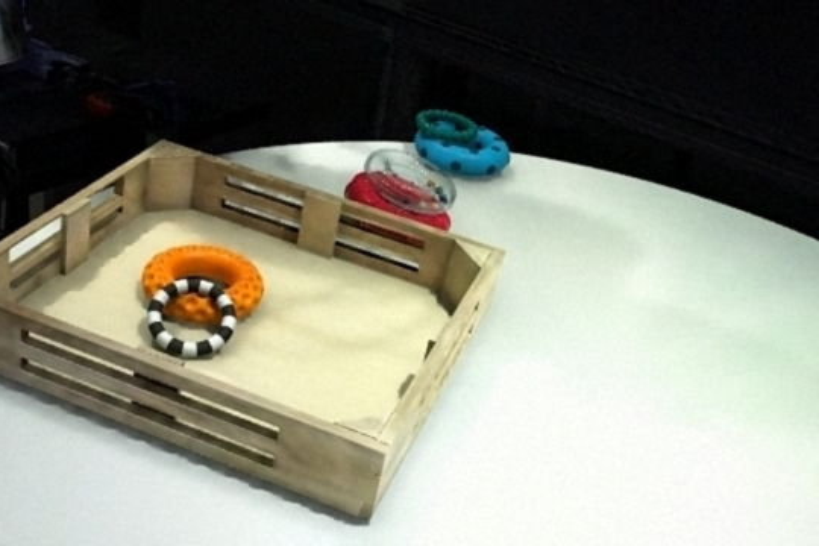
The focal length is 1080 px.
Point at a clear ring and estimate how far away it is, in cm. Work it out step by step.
Pixel: (405, 194)
Opposite edges: (367, 160), (453, 203)
Apparent size = sqrt((453 - 367)**2 + (203 - 160)**2) = 96 px
Real size ~ 8.2 cm
Distance = focal length * real size / apparent size = 1080 * 8.2 / 96 = 92.2 cm
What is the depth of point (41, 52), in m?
1.147
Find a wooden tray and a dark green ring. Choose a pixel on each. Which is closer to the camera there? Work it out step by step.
Wooden tray: pixel (43, 325), depth ~ 64.9 cm
Dark green ring: pixel (448, 117), depth ~ 110.6 cm
Depths: 64.9 < 110.6
Closer: wooden tray
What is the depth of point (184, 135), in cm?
112.4
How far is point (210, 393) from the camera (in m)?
0.622
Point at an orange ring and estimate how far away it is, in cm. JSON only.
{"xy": [173, 263], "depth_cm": 79.3}
